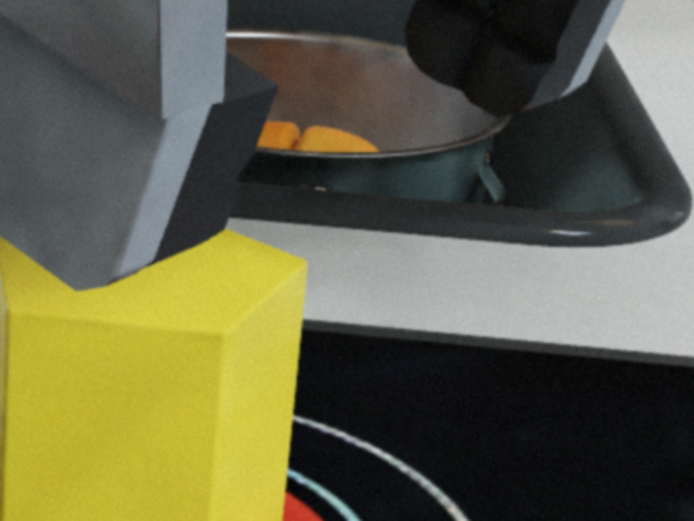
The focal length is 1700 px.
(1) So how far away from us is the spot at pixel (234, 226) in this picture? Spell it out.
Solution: Three hundred forty-two millimetres.
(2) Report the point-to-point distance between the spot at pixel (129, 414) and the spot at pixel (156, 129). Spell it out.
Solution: Seventy-six millimetres.
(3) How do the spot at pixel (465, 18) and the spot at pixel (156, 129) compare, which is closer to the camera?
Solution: The spot at pixel (156, 129).
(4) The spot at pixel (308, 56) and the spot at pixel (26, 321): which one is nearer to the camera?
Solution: The spot at pixel (26, 321).
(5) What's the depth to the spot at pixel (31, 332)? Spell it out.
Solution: One hundred ninety-one millimetres.
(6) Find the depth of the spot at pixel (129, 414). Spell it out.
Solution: One hundred ninety-four millimetres.
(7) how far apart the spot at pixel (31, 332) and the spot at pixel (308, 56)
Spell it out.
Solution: Three hundred forty-four millimetres.
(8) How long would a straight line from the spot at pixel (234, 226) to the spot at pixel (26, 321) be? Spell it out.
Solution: One hundred fifty-three millimetres.
